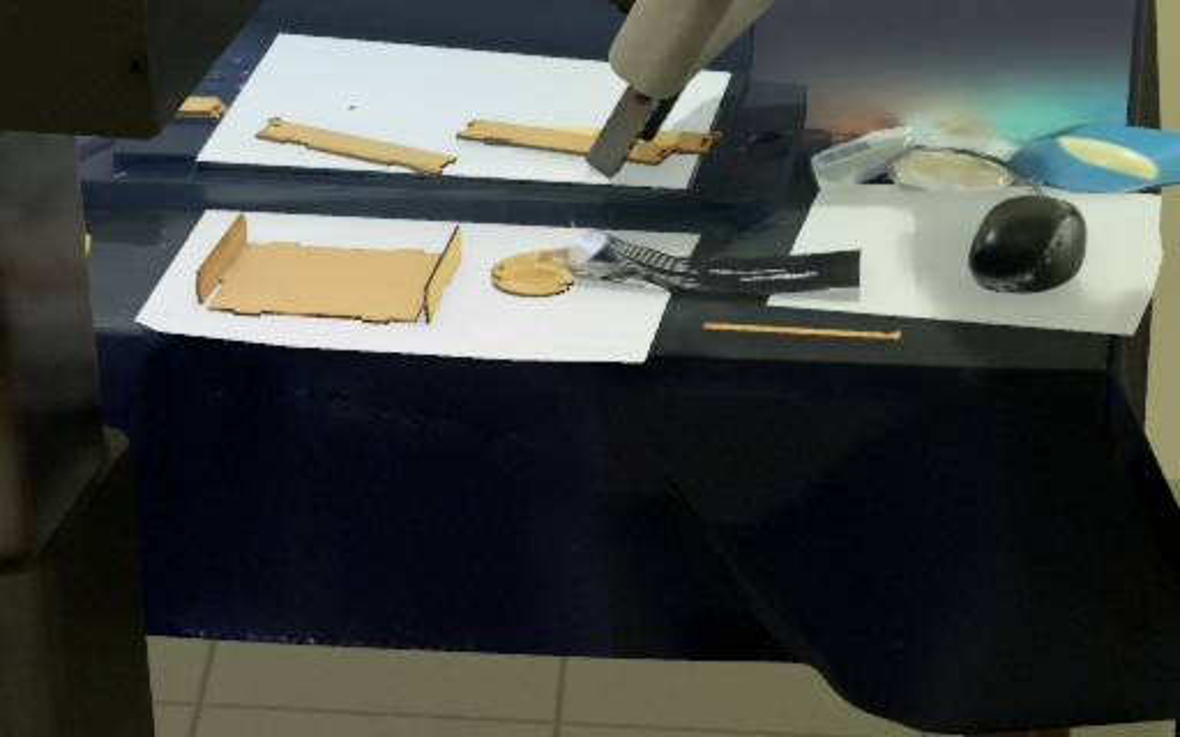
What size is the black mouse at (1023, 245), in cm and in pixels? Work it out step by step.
Actual span ≈ 6.6 cm
Edges: (970, 245), (1085, 245)
Span in pixels = 1085 − 970 = 115 px
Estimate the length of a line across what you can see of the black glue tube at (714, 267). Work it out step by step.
Actual span ≈ 18.5 cm
Edges: (535, 255), (859, 277)
Span in pixels = √((859 − 535)² + (277 − 255)²) = 325 px
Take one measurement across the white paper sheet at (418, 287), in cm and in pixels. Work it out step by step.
Actual span ≈ 29.2 cm
Edges: (164, 274), (668, 300)
Span in pixels = √((668 − 164)² + (300 − 274)²) = 505 px
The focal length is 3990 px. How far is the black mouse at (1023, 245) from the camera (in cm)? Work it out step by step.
Depth = focal length × actual span / span in pixels = 3990 × 6.6 / 115 = 229.0 cm
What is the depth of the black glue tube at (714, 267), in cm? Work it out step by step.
Depth = focal length × actual span / span in pixels = 3990 × 18.5 / 325 = 227.1 cm
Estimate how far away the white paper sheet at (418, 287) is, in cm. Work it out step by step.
Depth = focal length × actual span / span in pixels = 3990 × 29.2 / 505 = 230.7 cm
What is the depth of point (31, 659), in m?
1.797
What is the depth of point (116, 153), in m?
2.374
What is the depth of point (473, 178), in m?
2.330
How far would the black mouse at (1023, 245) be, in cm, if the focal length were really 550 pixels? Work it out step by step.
Depth = focal length × actual span / span in pixels = 550 × 6.6 / 115 = 31.6 cm
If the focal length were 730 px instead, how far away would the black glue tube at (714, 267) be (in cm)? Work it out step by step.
Depth = focal length × actual span / span in pixels = 730 × 18.5 / 325 = 41.6 cm
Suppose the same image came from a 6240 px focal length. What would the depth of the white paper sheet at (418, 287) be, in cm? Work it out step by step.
Depth = focal length × actual span / span in pixels = 6240 × 29.2 / 505 = 360.8 cm
